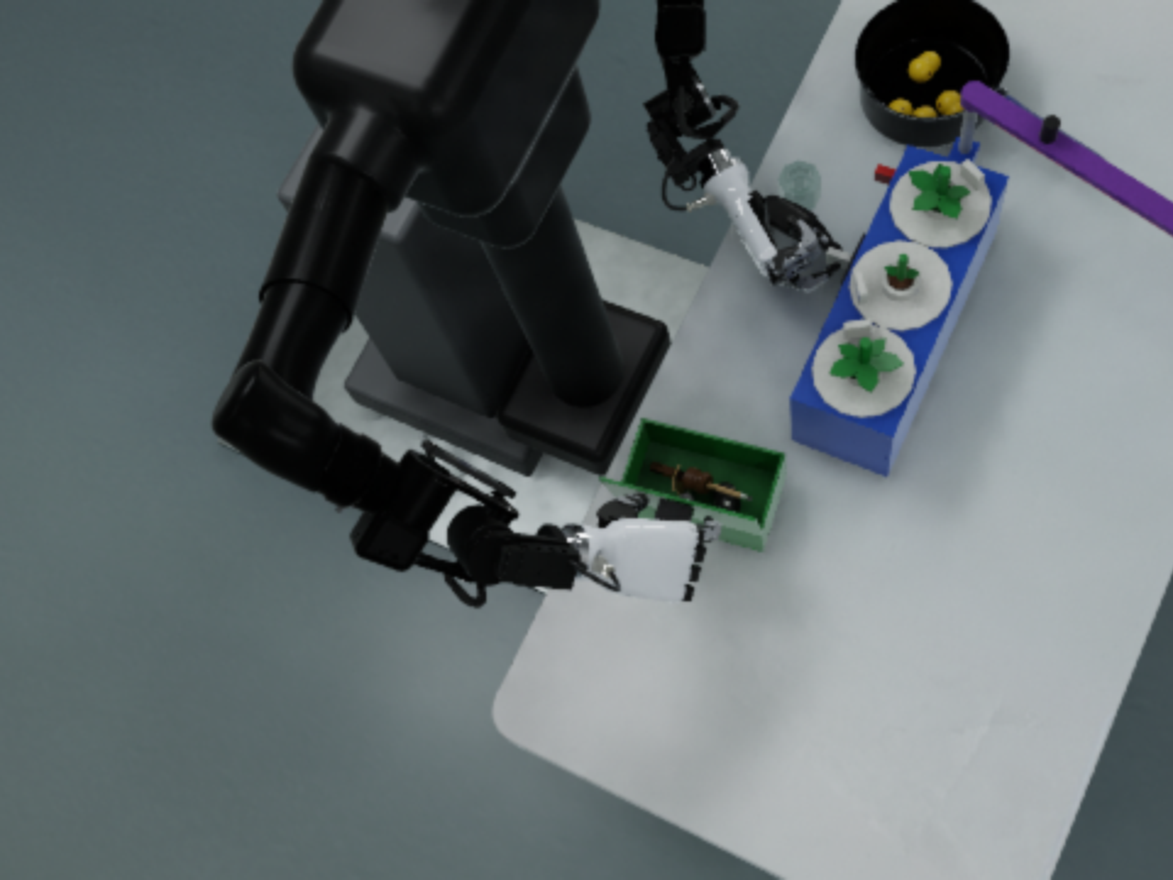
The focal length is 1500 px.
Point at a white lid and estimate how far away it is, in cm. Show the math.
Pixel: (880, 297)
Opposite edges: (851, 286), (953, 286)
Size in the image = 953 − 851 = 102 px
Actual size ≈ 10.9 cm
Distance from the camera = focal length × actual size ÷ size in the image = 1500 × 10.9 ÷ 102 = 160.3 cm
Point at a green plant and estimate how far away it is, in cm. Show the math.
Pixel: (939, 199)
Opposite edges: (889, 207), (991, 200)
Size in the image = √((991 − 889)² + (207 − 200)²) = 102 px
Actual size ≈ 10.6 cm
Distance from the camera = focal length × actual size ÷ size in the image = 1500 × 10.6 ÷ 102 = 155.9 cm
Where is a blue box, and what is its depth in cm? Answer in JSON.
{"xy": [856, 438], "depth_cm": 160.6}
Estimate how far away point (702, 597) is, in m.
1.669
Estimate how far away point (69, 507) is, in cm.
272.8
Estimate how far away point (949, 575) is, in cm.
162.0
